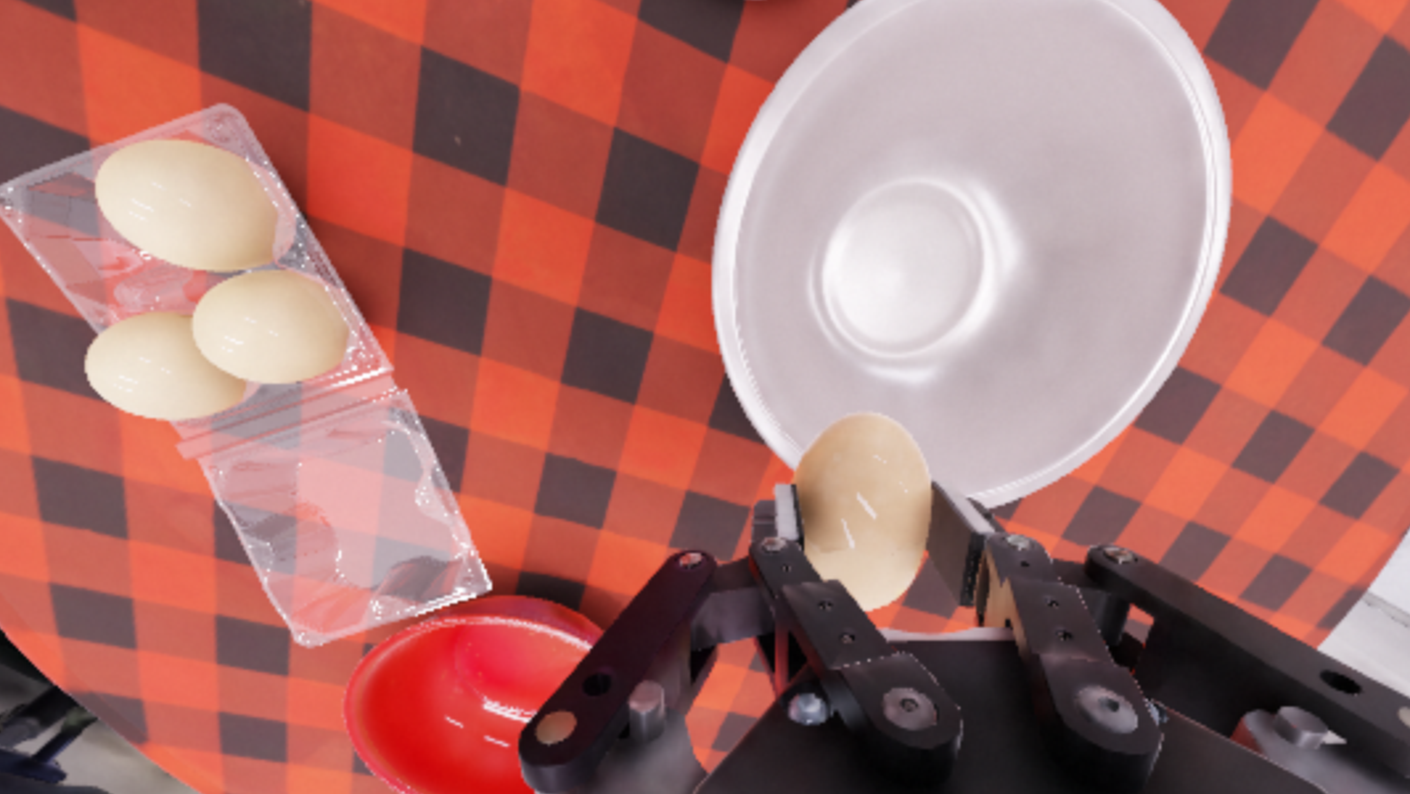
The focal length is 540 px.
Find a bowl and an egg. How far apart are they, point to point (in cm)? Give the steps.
Bowl: pixel (1035, 173), depth ≈ 24.4 cm
Egg: pixel (850, 469), depth ≈ 14.8 cm
Offset in the image plane ≈ 17.0 cm
Depth offset = 24.4 - 14.8 = 9.6 cm
Total distance = √(offset in the image plane² + depth offset²) = √(17.0² + 9.6²) = 19.5 cm
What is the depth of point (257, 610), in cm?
32.3
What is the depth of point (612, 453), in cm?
30.2
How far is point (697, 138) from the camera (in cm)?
24.4
